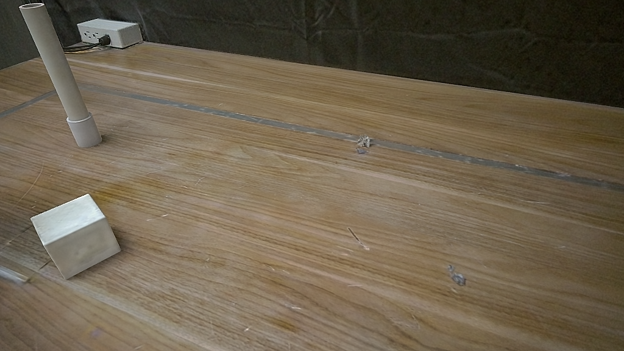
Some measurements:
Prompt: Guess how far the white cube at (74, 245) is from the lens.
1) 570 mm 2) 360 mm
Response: 2

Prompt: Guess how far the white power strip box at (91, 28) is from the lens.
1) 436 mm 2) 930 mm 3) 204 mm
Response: 2

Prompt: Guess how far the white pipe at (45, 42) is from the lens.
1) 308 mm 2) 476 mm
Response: 2

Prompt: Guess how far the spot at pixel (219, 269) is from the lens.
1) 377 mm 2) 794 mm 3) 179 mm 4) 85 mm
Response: 1

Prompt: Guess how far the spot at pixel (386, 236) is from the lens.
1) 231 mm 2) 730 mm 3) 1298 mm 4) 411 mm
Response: 4

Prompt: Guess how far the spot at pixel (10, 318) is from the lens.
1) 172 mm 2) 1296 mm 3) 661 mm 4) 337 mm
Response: 4

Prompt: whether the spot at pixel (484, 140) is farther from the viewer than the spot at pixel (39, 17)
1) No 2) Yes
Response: 2

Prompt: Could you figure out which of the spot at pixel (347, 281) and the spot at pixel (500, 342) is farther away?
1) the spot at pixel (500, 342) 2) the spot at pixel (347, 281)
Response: 2

